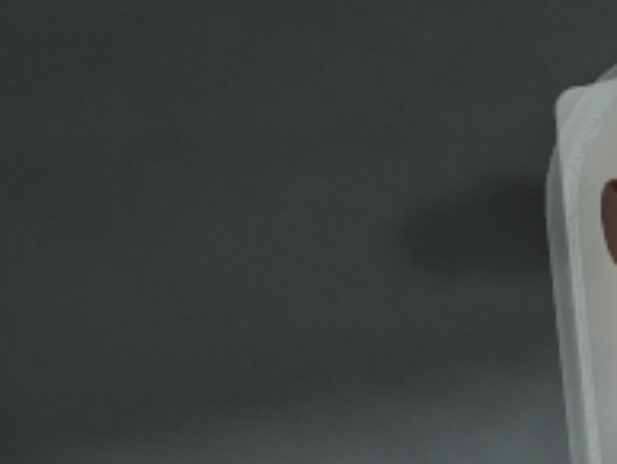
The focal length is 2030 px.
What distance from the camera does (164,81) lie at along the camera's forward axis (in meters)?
0.278

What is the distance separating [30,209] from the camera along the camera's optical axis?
0.917 feet

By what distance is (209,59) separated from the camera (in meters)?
0.279

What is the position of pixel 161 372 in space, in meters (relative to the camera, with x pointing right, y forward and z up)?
(-0.021, 0.289, -0.020)

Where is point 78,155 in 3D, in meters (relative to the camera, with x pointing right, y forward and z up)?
(-0.031, 0.279, 0.010)

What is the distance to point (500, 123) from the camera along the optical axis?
289 mm

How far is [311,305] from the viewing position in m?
0.291

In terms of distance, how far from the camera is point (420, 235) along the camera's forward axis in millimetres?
291

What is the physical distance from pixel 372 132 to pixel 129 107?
0.034 meters

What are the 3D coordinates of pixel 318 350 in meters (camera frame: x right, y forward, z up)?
(0.001, 0.293, -0.017)

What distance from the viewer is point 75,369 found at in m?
0.287

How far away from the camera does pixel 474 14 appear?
28.4cm

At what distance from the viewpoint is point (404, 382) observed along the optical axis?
296 mm
